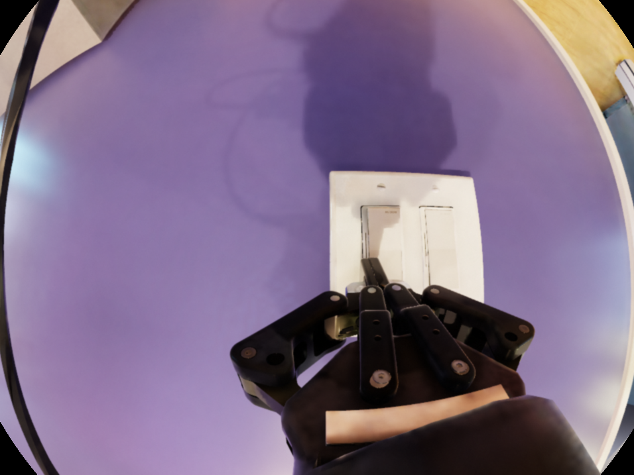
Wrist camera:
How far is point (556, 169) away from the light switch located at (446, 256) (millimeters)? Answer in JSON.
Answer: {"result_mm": 208}
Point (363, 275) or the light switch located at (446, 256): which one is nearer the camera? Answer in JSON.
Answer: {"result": "point (363, 275)"}
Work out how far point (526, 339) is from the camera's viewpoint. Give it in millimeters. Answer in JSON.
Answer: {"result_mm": 71}
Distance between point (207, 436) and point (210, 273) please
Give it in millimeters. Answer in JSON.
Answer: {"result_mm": 149}
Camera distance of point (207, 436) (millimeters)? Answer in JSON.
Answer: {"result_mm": 159}
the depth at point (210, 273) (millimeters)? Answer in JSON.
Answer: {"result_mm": 185}
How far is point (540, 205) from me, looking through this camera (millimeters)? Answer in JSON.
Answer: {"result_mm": 189}
